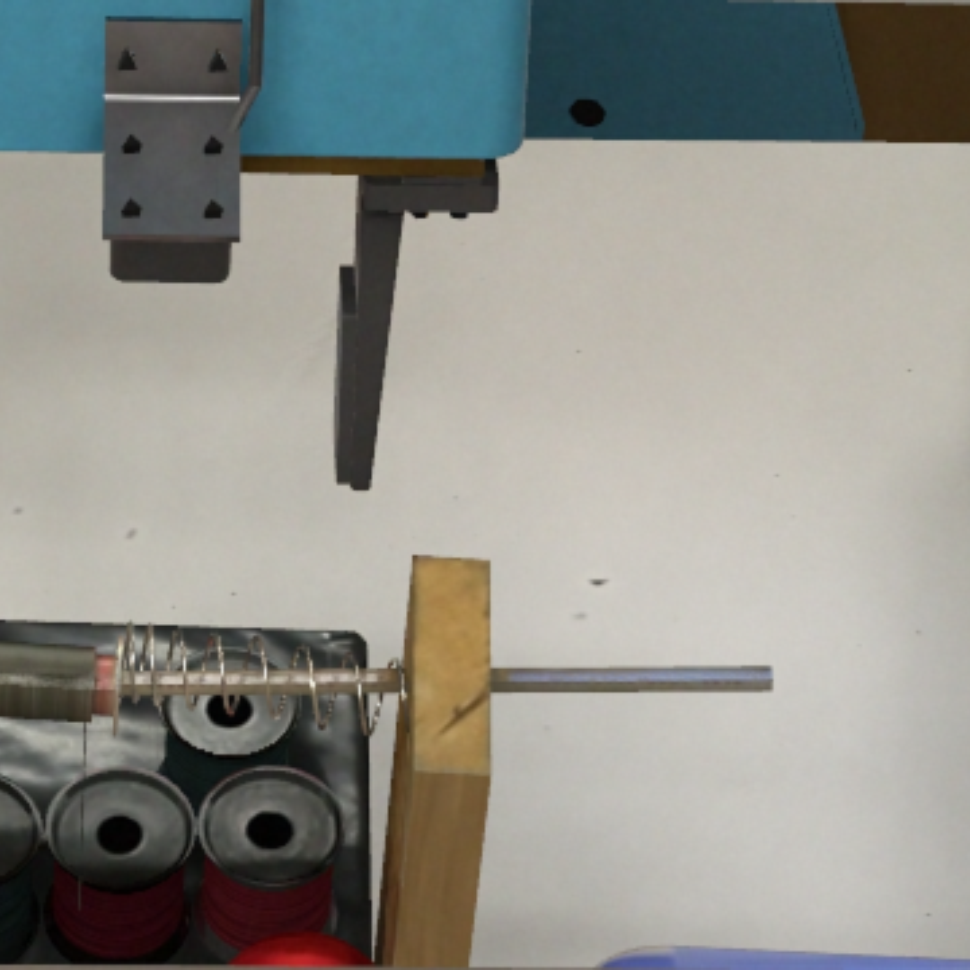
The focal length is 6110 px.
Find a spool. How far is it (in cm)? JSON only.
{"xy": [122, 917], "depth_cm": 130.3}
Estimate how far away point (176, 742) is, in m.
1.317
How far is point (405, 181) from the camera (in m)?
1.233
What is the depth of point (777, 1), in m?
2.231
